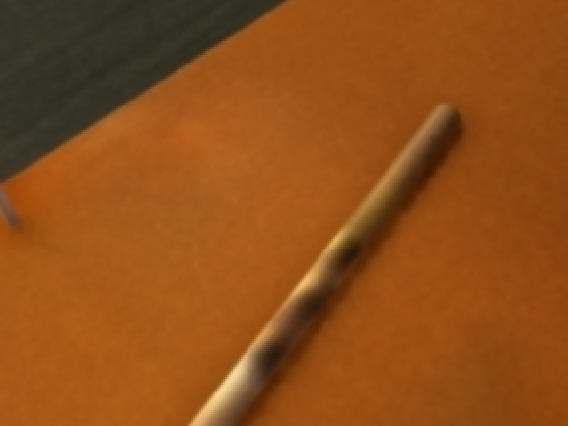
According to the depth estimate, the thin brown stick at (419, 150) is 0.23 m from the camera.
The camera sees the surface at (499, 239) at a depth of 0.21 m.
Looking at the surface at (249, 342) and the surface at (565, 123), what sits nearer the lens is the surface at (249, 342).
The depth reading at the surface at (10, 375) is 0.21 m.
